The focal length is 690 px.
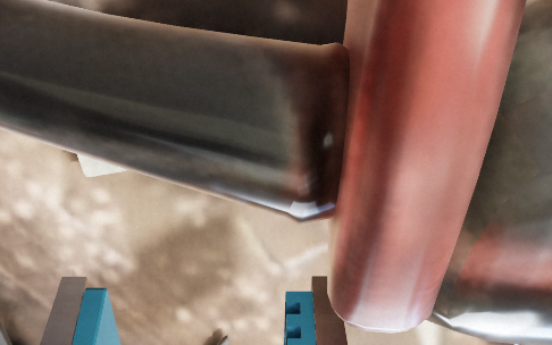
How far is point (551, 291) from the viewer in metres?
0.067

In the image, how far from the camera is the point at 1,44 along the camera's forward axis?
0.068 m

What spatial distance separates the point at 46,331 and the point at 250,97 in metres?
0.047

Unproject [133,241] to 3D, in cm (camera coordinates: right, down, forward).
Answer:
(-2.6, 1.3, 12.8)

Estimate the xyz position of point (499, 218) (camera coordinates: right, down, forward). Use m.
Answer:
(0.020, 0.004, 0.064)

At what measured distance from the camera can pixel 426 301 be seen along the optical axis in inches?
2.76

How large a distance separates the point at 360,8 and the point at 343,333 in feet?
0.149

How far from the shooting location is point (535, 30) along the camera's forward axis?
66 mm

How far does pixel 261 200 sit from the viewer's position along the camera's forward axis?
72mm

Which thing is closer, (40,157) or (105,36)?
(105,36)

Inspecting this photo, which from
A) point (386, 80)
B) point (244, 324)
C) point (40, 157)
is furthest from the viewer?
point (244, 324)

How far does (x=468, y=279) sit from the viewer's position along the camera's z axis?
0.069 meters

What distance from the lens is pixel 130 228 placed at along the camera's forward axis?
12.6 centimetres

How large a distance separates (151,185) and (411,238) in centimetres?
6.8

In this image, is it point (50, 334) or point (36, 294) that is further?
point (36, 294)

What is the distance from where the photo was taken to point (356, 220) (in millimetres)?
63

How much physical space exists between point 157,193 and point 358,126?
0.070m

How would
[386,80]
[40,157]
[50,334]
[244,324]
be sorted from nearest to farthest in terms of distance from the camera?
[386,80], [50,334], [40,157], [244,324]

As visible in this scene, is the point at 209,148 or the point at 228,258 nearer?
the point at 209,148

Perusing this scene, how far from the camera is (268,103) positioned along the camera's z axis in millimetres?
67

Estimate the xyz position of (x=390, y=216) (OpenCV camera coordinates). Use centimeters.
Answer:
(1.0, 0.4, 6.1)

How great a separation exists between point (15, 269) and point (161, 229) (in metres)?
0.030
